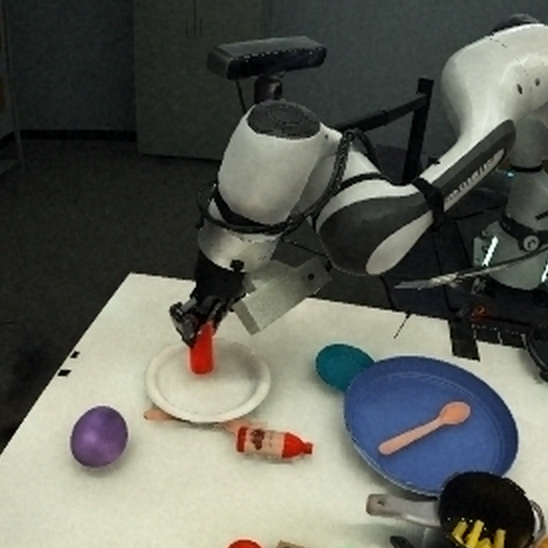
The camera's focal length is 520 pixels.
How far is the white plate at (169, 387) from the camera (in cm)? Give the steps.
Physical size ≈ 17.7 cm
Edge pixels: (144, 380), (270, 380)
Size in the image = 270 − 144 = 126 px
Depth = focal length × physical size ÷ size in the image = 520 × 17.7 ÷ 126 = 73.0 cm
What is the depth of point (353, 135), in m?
0.479
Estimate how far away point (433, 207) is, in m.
0.471
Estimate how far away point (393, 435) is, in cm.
66.4
